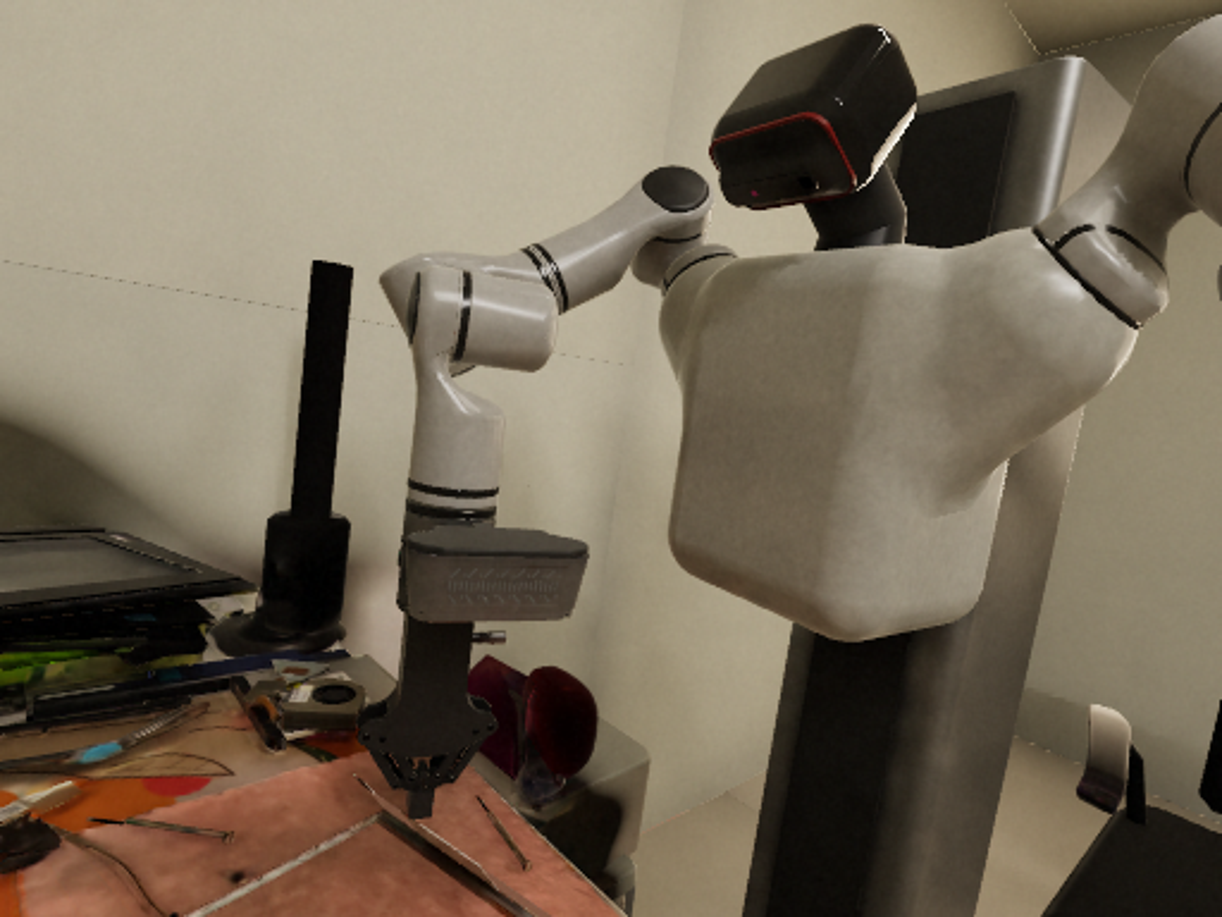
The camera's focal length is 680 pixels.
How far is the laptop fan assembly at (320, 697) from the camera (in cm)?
62.2
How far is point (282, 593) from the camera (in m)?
0.790
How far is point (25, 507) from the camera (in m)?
0.789
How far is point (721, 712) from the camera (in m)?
1.867
